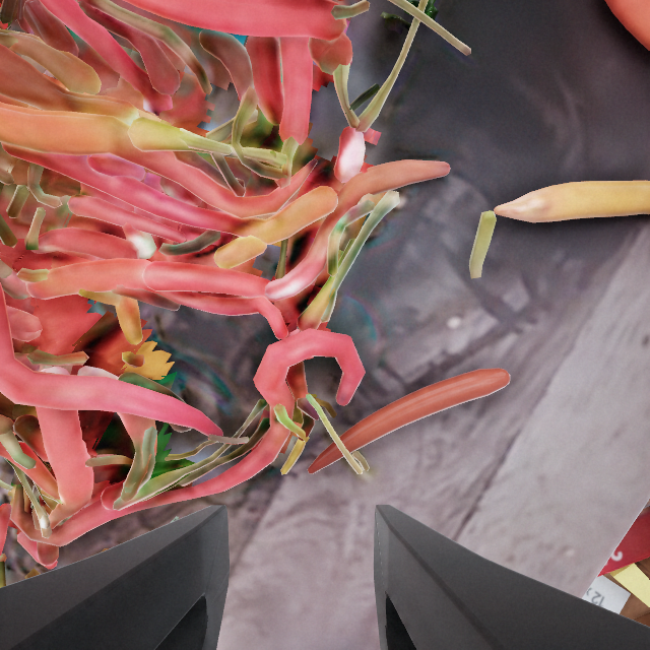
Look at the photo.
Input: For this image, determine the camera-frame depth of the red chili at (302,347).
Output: 12.5 cm
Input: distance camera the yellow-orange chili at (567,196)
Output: 12.1 cm
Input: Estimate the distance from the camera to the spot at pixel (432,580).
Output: 4.1 cm
